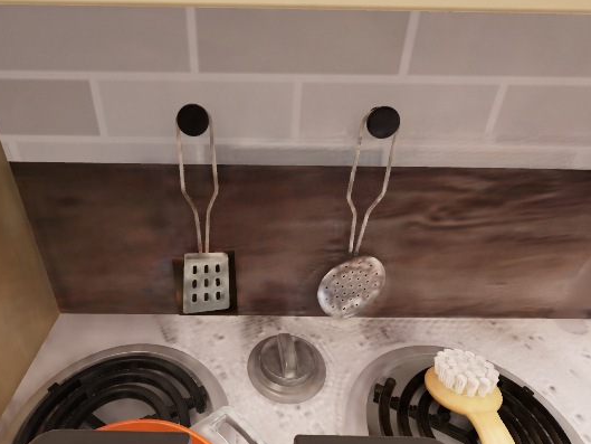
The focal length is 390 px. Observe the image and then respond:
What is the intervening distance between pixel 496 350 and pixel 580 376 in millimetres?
52

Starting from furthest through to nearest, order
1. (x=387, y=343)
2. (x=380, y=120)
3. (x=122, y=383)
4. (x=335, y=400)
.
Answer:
1. (x=387, y=343)
2. (x=335, y=400)
3. (x=122, y=383)
4. (x=380, y=120)

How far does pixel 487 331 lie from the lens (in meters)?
0.327

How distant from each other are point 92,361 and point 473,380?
0.771ft

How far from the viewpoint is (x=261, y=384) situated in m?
0.261

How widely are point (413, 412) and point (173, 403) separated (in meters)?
0.144

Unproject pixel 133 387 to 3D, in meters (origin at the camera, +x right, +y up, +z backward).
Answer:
(-0.100, -0.101, -0.233)

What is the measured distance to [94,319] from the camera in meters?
0.298

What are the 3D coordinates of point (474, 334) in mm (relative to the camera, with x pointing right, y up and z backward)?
(134, -87, -322)

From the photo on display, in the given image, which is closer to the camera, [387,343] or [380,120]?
[380,120]

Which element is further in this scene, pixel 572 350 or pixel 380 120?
pixel 572 350

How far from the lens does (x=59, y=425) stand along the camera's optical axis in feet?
0.704

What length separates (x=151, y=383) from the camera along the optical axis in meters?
0.241

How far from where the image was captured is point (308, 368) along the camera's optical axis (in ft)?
0.874

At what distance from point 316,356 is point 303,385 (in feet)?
0.087

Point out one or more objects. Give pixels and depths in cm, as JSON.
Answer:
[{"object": "hanging slotted turner", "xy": [211, 257], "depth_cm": 26.7}, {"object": "stove knob", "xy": [294, 365], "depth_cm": 25.9}, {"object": "hanging metal skimmer", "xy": [327, 305], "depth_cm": 28.9}]

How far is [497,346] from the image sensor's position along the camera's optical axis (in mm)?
315

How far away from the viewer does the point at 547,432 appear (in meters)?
0.247
